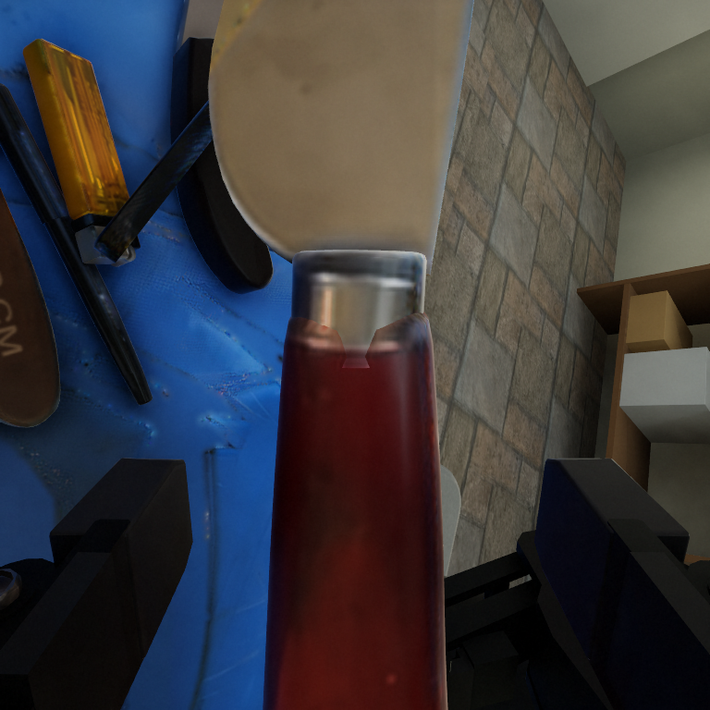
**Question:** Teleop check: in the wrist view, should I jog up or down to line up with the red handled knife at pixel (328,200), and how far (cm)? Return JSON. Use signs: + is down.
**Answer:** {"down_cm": -4.3}

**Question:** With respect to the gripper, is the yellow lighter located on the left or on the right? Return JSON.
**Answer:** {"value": "left"}

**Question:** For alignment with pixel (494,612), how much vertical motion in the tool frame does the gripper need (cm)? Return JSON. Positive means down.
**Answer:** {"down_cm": 5.2}

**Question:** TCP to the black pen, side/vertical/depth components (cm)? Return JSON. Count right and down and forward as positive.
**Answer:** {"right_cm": -10.0, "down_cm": -0.7, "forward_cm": 12.6}

